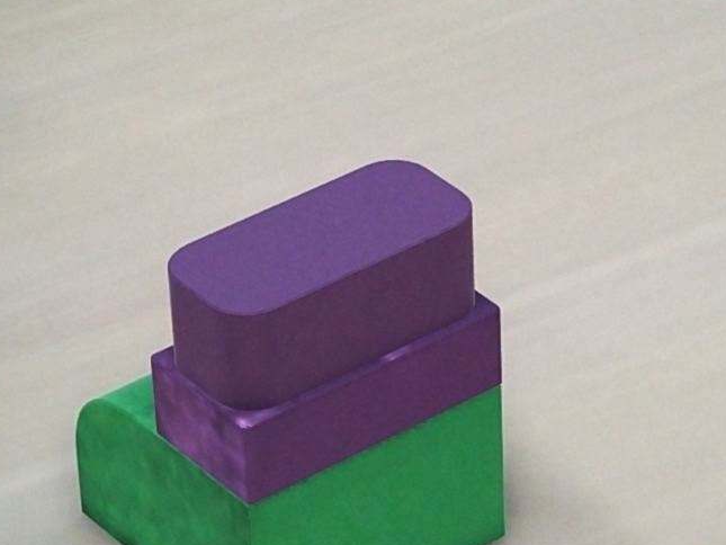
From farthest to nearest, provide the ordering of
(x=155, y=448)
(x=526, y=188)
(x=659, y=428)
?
(x=526, y=188), (x=659, y=428), (x=155, y=448)

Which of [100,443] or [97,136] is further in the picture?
[97,136]

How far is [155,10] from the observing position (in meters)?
1.011

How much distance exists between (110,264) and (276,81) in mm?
85

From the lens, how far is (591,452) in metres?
0.852

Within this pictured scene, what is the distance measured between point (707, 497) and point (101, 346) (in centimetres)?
14.2

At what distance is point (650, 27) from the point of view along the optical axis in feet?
3.265

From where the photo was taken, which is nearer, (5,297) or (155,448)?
(155,448)

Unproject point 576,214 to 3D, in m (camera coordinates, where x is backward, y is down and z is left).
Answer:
(-0.927, -0.013, -0.049)

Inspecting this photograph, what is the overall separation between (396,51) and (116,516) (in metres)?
0.201

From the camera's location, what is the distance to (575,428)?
0.859 metres

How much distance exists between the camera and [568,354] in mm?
882

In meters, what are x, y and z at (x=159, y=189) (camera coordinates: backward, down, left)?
(-0.943, -0.019, 0.047)

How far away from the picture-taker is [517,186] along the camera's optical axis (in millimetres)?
938

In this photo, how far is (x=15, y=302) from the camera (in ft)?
2.975

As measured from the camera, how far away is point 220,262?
0.774 m

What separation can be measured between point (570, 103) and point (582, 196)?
0.041m
